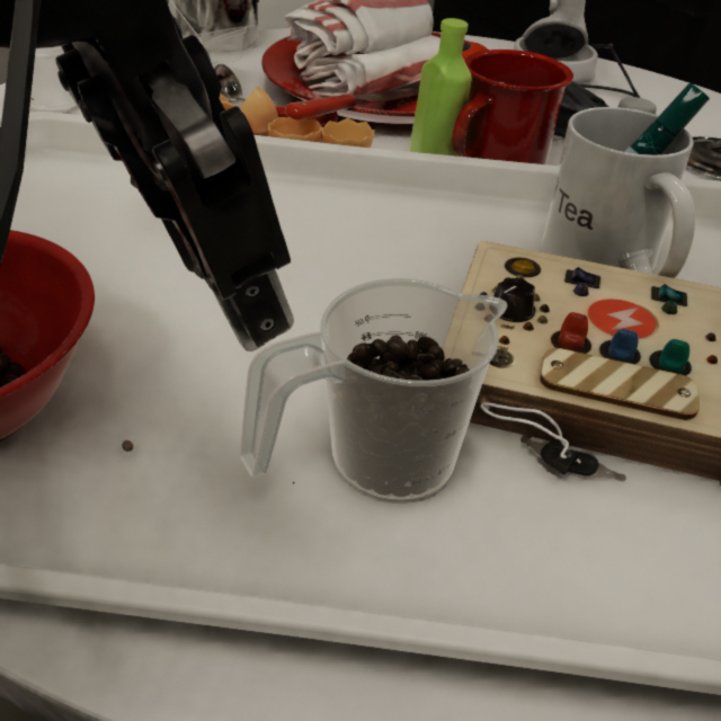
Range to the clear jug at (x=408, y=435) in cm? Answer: 37.9
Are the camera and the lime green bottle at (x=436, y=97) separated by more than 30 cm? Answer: yes
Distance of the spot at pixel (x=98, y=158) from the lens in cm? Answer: 68.6
